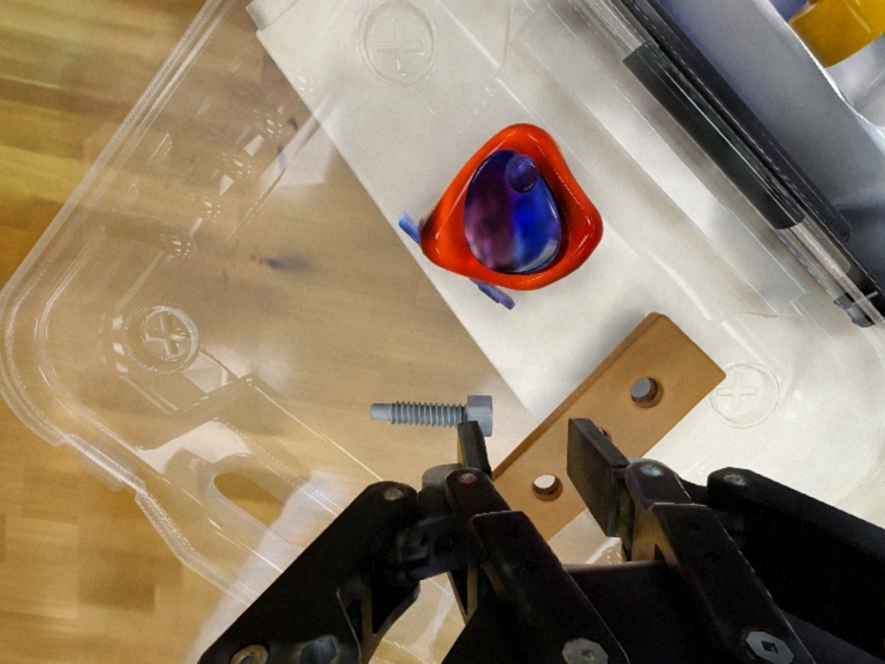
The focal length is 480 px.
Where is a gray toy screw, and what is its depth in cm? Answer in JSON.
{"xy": [406, 412], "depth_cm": 20.6}
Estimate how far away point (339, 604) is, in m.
0.080
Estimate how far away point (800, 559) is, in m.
0.108
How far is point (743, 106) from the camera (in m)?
0.167
